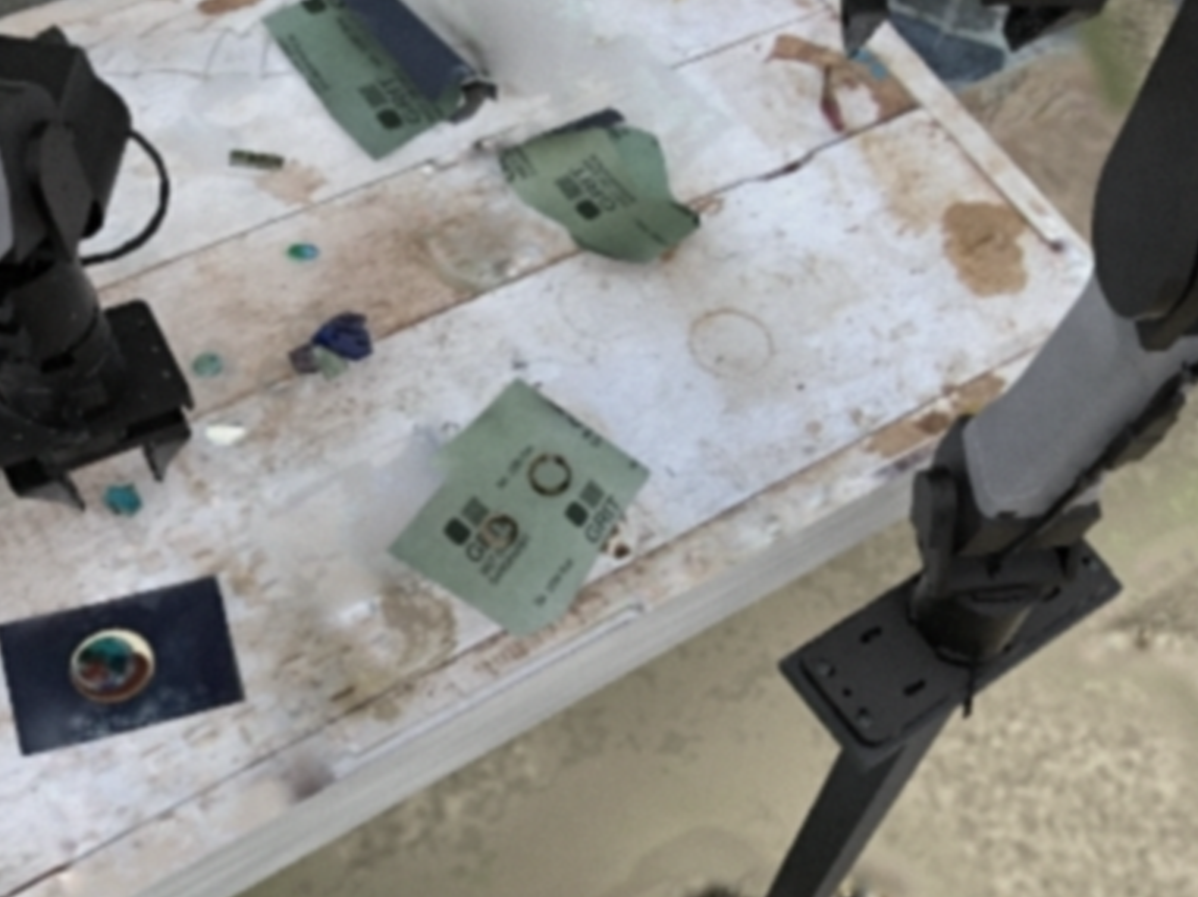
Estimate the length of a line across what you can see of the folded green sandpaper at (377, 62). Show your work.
Physical span ≈ 9.2 cm
Opposite edges: (326, 109), (422, 21)
Span in pixels = √((422 − 326)² + (109 − 21)²) = 130 px
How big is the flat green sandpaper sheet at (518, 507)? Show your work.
Physical span ≈ 11.5 cm
Opposite edges: (436, 453), (595, 559)
Span in pixels = √((595 − 436)² + (559 − 453)²) = 191 px
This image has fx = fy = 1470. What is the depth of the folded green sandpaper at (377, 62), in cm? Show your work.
Distance = focal length × physical span / span in pixels = 1470 × 9.2 / 130 = 104.0 cm
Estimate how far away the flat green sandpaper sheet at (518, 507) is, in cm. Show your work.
Distance = focal length × physical span / span in pixels = 1470 × 11.5 / 191 = 88.5 cm
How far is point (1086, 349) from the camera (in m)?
0.61
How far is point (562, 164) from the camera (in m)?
0.97
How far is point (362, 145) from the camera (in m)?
0.96
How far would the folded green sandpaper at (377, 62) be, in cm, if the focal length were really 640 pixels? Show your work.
Distance = focal length × physical span / span in pixels = 640 × 9.2 / 130 = 45.3 cm
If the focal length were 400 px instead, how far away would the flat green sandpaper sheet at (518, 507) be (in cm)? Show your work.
Distance = focal length × physical span / span in pixels = 400 × 11.5 / 191 = 24.1 cm
